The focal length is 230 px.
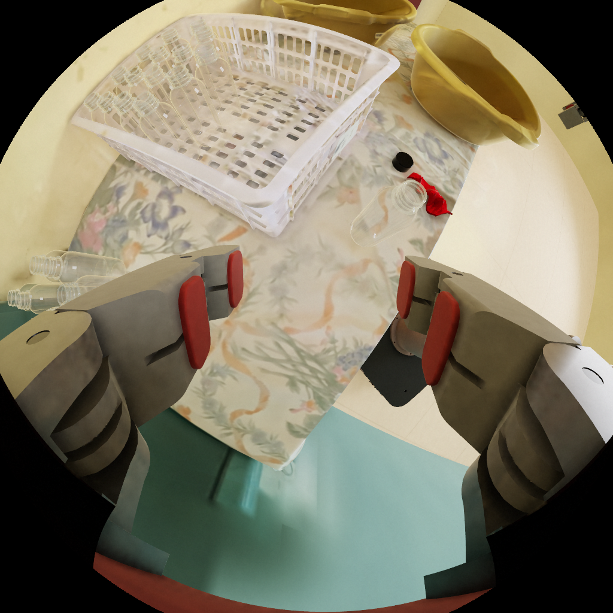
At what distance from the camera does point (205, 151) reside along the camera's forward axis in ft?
1.046

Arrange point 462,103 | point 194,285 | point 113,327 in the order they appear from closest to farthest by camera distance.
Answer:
point 113,327 < point 194,285 < point 462,103

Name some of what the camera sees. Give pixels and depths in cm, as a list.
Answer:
- yellow basin (475, 113): 24.4 cm
- white plastic crate (311, 154): 18.1 cm
- clear bottle (387, 215): 22.2 cm
- red cloth (431, 206): 35.0 cm

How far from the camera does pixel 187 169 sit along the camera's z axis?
0.573 feet

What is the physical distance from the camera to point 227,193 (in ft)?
0.591

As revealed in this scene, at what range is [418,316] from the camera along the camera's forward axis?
11.0cm

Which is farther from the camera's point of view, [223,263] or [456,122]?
[456,122]

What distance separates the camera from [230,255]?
0.385 feet

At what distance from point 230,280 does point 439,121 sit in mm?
556

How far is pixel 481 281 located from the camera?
0.253 ft

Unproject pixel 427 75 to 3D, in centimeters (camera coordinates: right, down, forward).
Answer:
(23.5, -44.8, 24.4)

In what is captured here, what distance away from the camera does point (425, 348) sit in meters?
0.079

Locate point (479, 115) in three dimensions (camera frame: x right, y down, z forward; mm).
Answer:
(323, -357, 242)

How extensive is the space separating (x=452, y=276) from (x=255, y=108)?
17.99 inches

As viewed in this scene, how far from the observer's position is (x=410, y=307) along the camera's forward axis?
0.375 feet

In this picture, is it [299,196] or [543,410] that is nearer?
[543,410]

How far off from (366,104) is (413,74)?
264 mm

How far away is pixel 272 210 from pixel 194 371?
0.210 metres
